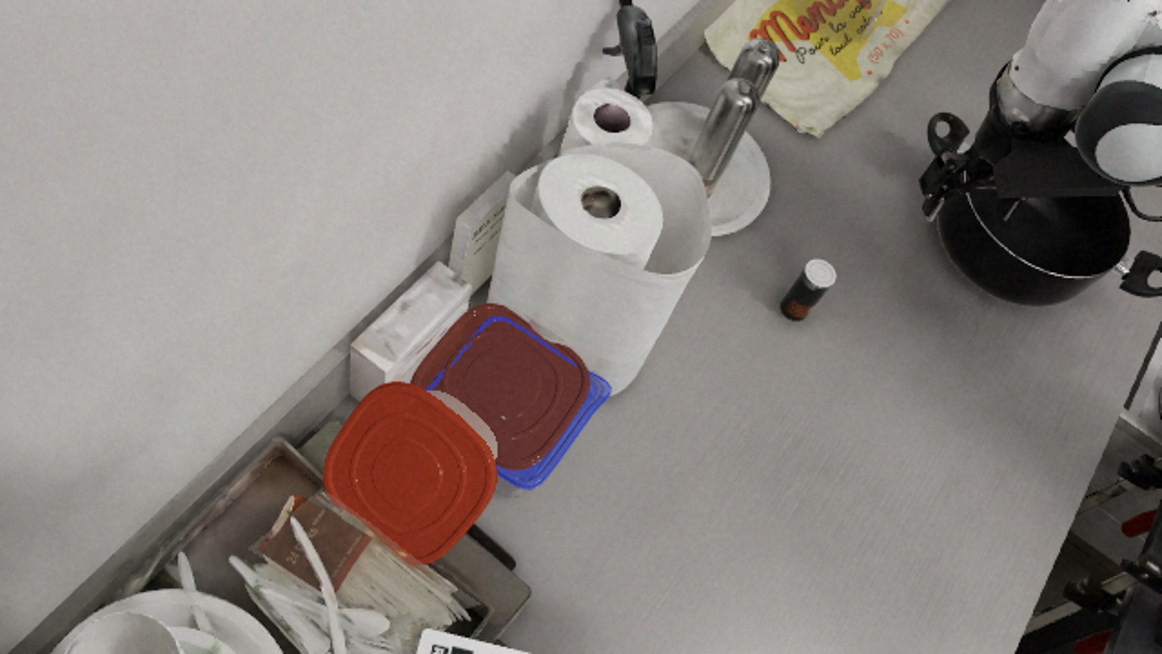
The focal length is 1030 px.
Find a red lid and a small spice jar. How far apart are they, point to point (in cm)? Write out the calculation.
Red lid: at (529, 416), depth ≈ 110.7 cm
Small spice jar: at (797, 293), depth ≈ 129.9 cm
Offset in the image plane ≈ 35.6 cm
Depth offset = 129.9 - 110.7 = 19.2 cm
Total distance = √(offset in the image plane² + depth offset²) = √(35.6² + 19.2²) = 40.4 cm
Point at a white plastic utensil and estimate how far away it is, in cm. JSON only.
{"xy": [316, 644], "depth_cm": 93.6}
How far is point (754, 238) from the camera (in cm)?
139.9
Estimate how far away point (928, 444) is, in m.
1.295
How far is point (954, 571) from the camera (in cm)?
121.5
